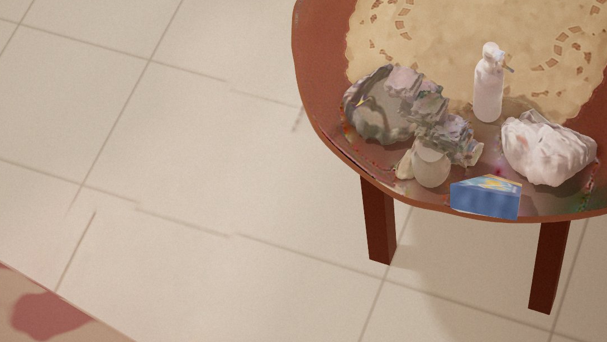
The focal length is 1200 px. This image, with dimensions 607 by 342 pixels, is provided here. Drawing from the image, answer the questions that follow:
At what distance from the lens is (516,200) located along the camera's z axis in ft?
5.553

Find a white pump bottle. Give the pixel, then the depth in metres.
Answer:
(495,77), 1.804 metres

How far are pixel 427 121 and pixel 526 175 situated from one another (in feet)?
0.618

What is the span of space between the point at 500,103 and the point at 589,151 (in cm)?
15.4

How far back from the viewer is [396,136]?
186.7 centimetres

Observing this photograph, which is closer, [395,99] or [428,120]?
[428,120]

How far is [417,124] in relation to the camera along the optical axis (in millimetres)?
1801

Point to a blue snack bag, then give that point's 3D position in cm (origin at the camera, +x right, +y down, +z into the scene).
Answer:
(468,195), at (23.5, 3.5, 171.1)

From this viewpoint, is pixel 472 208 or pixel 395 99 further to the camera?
pixel 395 99

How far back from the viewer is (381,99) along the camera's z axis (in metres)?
1.898

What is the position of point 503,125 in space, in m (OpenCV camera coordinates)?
(0.308, -0.070, 1.845)

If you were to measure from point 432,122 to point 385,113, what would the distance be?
4.67 inches

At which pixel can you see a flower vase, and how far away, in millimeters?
(432, 154), 1795 millimeters

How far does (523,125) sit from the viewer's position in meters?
1.822

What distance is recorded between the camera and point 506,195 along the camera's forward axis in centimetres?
169.5

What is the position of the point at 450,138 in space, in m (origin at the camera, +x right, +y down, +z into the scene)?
(0.211, -0.046, 1.724)

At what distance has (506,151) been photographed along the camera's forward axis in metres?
1.825

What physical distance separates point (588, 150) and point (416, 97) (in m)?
0.292

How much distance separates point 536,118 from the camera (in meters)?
1.881
